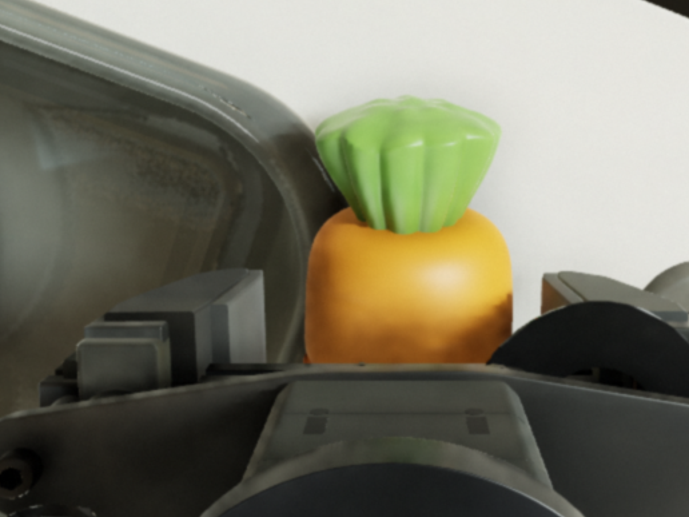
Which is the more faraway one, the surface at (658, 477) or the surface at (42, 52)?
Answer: The surface at (42, 52).
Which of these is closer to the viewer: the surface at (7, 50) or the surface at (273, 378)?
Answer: The surface at (273, 378).
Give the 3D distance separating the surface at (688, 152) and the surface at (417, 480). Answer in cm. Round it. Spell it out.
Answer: Thirteen centimetres.
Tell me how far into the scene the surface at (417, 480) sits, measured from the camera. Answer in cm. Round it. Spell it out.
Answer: Six centimetres.
